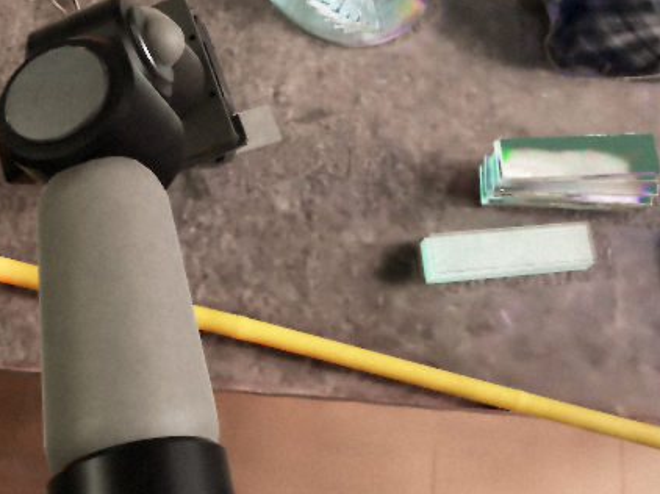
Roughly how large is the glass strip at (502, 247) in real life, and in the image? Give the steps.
Real span ≈ 11.8 cm
Opposite edges: (431, 253), (592, 240)
Span in pixels = √((592 − 431)² + (253 − 240)²) = 162 px
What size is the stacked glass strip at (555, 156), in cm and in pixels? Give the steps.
Real span ≈ 11.7 cm
Opposite edges: (500, 159), (656, 153)
Span in pixels = √((656 − 500)² + (159 − 153)²) = 156 px
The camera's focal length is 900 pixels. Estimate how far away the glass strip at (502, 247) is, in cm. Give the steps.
Depth = focal length × real span / span in pixels = 900 × 11.8 / 162 = 65.6 cm
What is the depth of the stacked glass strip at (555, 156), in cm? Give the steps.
Depth = focal length × real span / span in pixels = 900 × 11.7 / 156 = 67.5 cm
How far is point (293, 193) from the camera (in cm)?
64.9
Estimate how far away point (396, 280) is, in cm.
63.7
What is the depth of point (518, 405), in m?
0.605
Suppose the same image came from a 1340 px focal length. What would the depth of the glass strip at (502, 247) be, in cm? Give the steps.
Depth = focal length × real span / span in pixels = 1340 × 11.8 / 162 = 97.6 cm
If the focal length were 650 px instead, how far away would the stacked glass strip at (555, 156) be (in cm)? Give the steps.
Depth = focal length × real span / span in pixels = 650 × 11.7 / 156 = 48.7 cm
